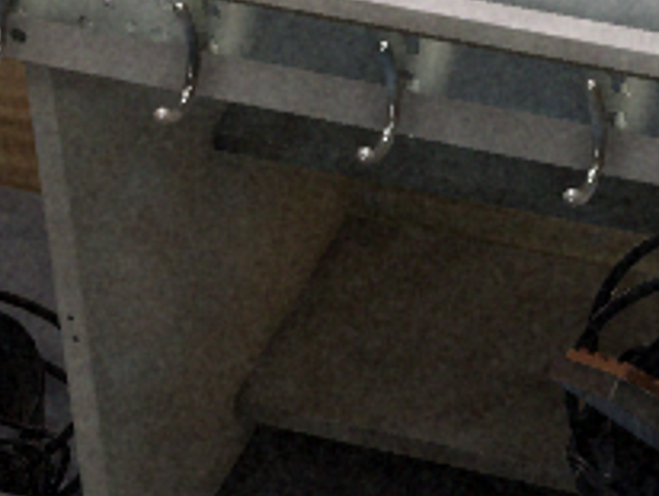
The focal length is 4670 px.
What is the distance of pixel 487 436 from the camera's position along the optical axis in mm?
2021

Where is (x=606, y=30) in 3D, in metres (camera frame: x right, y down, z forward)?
(0.099, -0.077, 1.664)

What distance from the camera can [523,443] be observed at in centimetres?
201.6

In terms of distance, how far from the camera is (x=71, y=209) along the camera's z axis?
1841mm

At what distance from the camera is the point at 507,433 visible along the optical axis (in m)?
2.021

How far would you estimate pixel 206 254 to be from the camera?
1.989 m

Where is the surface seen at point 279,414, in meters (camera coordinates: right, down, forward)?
(-0.022, 0.073, 2.049)

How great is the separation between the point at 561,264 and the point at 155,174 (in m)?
0.263

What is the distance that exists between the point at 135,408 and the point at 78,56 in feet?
0.753

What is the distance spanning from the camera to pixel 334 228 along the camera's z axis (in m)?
2.136

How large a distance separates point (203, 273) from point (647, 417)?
3.780ft

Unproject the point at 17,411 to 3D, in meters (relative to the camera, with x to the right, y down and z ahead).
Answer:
(-0.138, 0.072, 2.075)

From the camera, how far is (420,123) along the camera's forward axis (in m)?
1.717

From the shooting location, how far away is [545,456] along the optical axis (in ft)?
6.588

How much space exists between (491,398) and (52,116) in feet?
1.023

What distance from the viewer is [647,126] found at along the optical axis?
1.671 m

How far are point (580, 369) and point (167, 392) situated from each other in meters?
1.135
